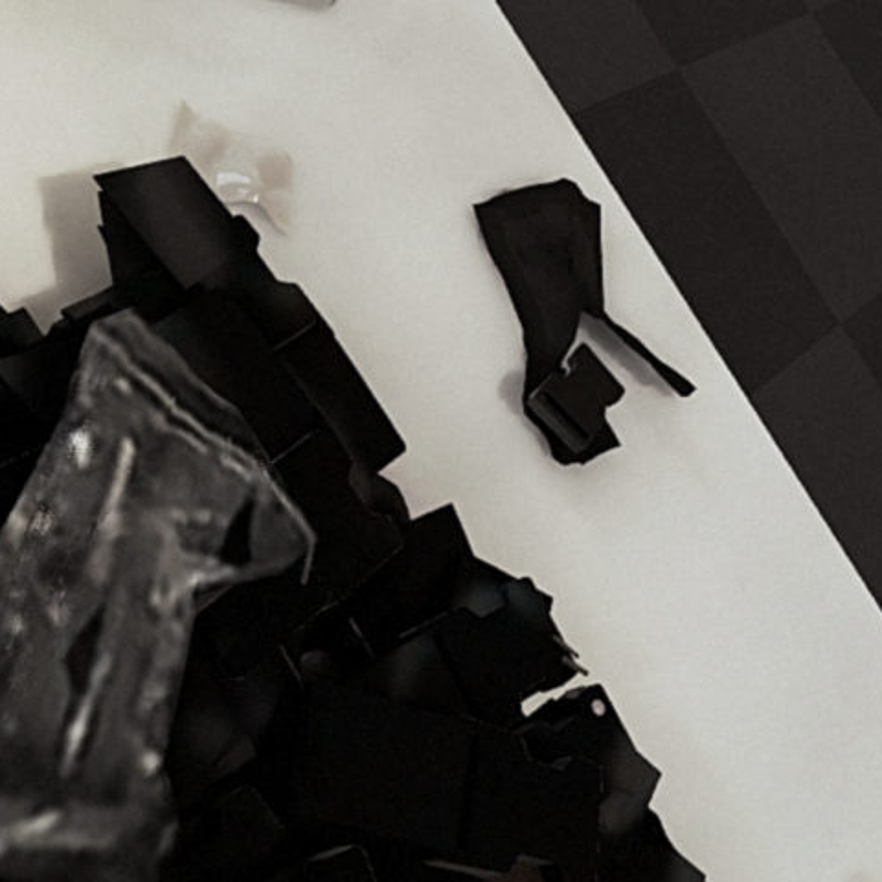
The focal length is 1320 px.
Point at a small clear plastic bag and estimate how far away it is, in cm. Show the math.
Position in the image: (272, 168)
Edges: (172, 136), (290, 193)
Apparent size = sqrt((290 - 172)**2 + (193 - 136)**2) = 131 px
Real size ~ 5.7 cm
Distance = focal length * real size / apparent size = 1320 * 5.7 / 131 = 57.4 cm
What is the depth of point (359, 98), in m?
0.63
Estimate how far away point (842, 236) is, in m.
2.27
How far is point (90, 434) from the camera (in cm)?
32.3
